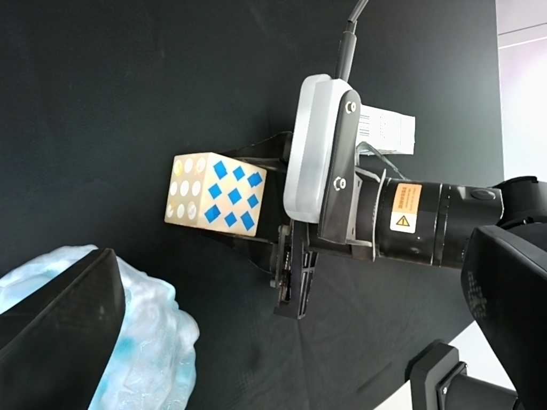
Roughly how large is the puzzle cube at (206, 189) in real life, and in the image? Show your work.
True size ≈ 7.6 cm
Edges: (170, 184), (261, 199)
Apparent size = √((261 - 170)² + (199 - 184)²) = 92 px
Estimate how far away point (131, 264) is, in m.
0.34
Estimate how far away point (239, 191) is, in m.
0.33
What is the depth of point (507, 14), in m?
0.74
